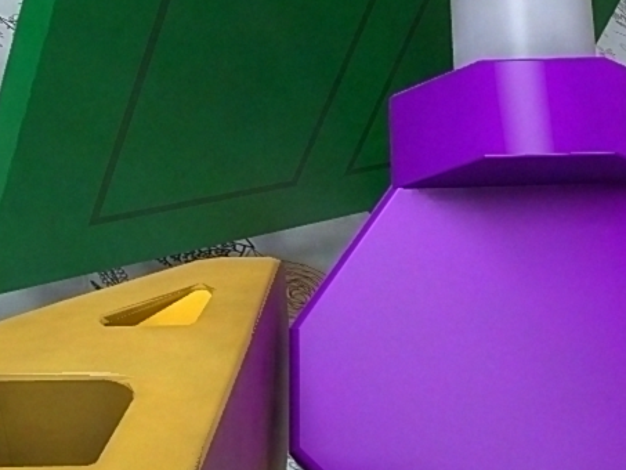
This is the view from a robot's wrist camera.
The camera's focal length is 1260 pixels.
Operator: The point at (x=156, y=13) or the wing screw at (x=499, y=293): which one is nearer the camera?
Robot: the wing screw at (x=499, y=293)
Operator: If I'm looking through this camera, how far away is the point at (x=347, y=299)?
Robot: 0.082 meters
Operator: I need the depth offset of the point at (x=296, y=216) relative to the point at (x=575, y=469), please.
Robot: 0.373 meters
Operator: How long would a straight line from the point at (x=261, y=300) to the wing screw at (x=499, y=293) be?
Robot: 0.016 meters
Operator: Between the point at (x=296, y=216) and the point at (x=575, y=469), how far is it?
Robot: 0.374 meters
Operator: I want to know how far the point at (x=347, y=469) is from the camera.
Robot: 0.079 meters
Operator: I need the actual distance from the point at (x=542, y=152) to the point at (x=347, y=299), not the on-screen one.
Robot: 0.016 meters
Operator: For this image, is the point at (x=261, y=300) less than 0.06 meters away from the camera? True or false?
Robot: false
